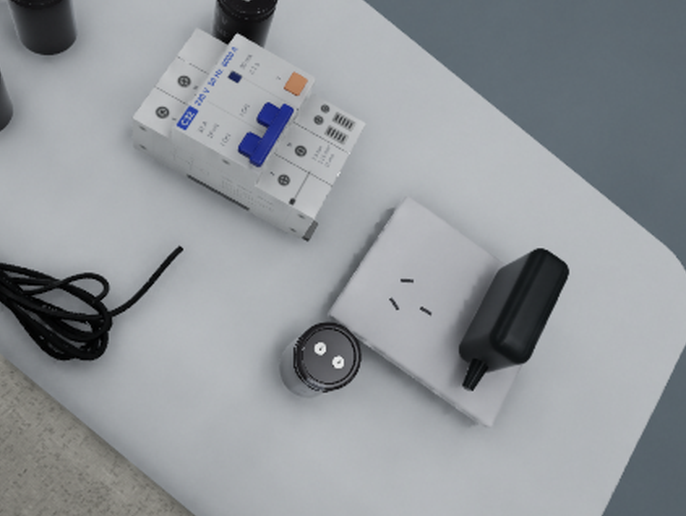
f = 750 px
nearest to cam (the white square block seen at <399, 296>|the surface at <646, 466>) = The white square block seen at <399, 296>
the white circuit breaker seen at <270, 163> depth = 364 mm
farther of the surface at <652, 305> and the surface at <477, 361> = The surface at <652, 305>
